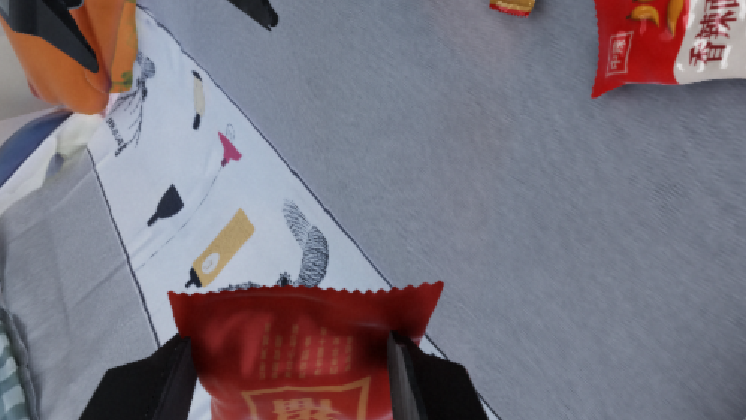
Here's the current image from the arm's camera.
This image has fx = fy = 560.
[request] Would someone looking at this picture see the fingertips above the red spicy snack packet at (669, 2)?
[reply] no
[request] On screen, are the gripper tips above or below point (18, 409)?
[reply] above
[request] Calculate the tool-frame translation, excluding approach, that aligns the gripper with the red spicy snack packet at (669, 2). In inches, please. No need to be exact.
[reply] 5 in to the right and 3 in up
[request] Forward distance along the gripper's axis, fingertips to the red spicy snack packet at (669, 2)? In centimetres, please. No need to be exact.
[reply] 8 cm
